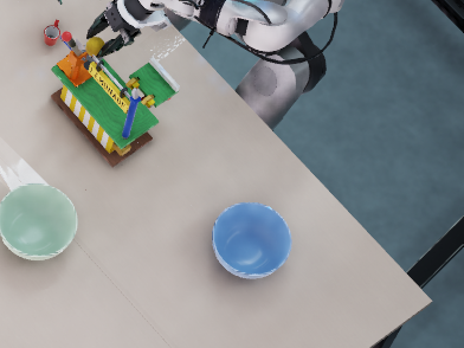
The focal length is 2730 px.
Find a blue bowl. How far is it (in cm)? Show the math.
Location: (261, 231)
Endpoints: (212, 240), (292, 240)
Span in pixels = 292 - 212 = 80 px
True span ≈ 13.1 cm
Distance from the camera = focal length × true span / span in pixels = 2730 × 13.1 / 80 = 447.0 cm
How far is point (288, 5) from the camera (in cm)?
430.8
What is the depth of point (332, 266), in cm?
449.3
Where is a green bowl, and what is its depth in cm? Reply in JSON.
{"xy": [34, 231], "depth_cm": 445.4}
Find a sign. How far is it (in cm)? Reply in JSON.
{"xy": [111, 91], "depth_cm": 440.5}
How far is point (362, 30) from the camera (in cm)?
561.4
